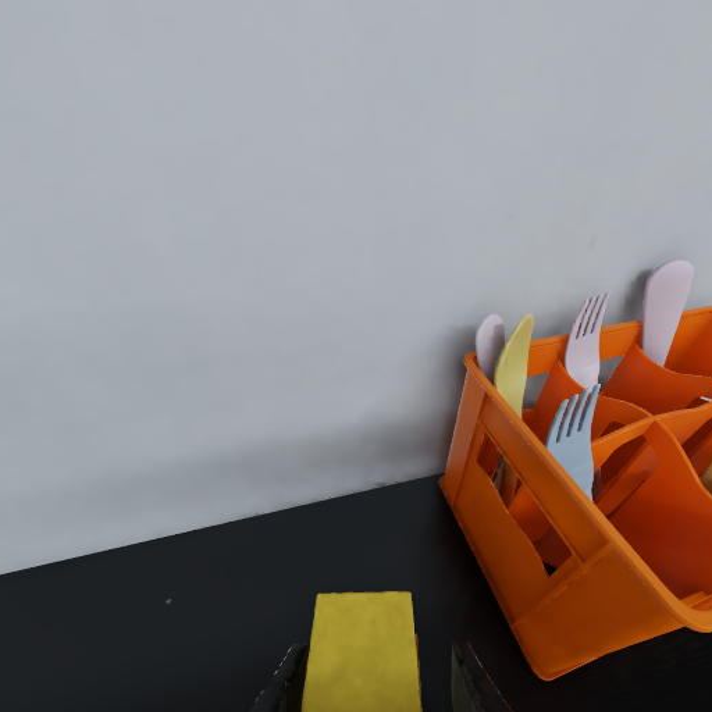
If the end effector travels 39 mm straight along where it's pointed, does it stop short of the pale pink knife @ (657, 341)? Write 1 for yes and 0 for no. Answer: 1
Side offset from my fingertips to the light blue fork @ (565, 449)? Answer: Right by 80 mm
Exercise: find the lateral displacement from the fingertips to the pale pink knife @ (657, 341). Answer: Right by 175 mm
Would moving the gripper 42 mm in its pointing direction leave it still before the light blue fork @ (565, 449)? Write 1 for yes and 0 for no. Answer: 0
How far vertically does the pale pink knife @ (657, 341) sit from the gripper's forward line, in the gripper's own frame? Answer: Up by 128 mm
